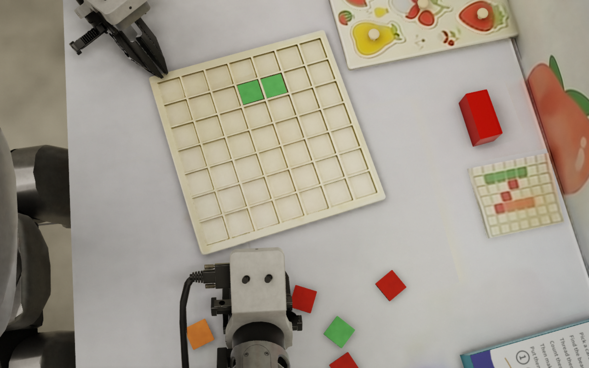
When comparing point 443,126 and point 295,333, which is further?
point 443,126

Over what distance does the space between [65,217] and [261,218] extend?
0.897 ft

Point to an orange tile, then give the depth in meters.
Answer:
(202, 333), 0.705 meters

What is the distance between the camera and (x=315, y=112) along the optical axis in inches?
30.38

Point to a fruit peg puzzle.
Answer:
(444, 32)

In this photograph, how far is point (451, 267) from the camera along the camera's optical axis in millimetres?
738

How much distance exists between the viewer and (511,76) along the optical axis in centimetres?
79.9

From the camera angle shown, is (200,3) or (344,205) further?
(200,3)

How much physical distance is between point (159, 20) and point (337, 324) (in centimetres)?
41.3

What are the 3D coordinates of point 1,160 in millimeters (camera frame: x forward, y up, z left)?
(481, 17, 213)

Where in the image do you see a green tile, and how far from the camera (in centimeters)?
(274,82), 77.5 centimeters

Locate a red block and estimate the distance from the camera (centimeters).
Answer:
(485, 130), 74.9 centimeters

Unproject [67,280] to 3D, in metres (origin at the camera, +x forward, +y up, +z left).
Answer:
(1.440, -0.211, 0.494)

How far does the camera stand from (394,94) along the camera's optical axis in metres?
0.786

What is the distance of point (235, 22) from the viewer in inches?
31.46

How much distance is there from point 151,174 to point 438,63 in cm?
36.5

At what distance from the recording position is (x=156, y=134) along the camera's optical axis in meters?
0.760

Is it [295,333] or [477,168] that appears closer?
[295,333]

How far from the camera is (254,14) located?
803 millimetres

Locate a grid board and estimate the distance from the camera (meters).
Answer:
(227, 176), 0.748 meters

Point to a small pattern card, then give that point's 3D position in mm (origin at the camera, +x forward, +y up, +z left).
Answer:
[517,183], at (763, 0, -257)

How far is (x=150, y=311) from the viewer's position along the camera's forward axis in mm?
711

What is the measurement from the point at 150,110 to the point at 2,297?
13.05 inches
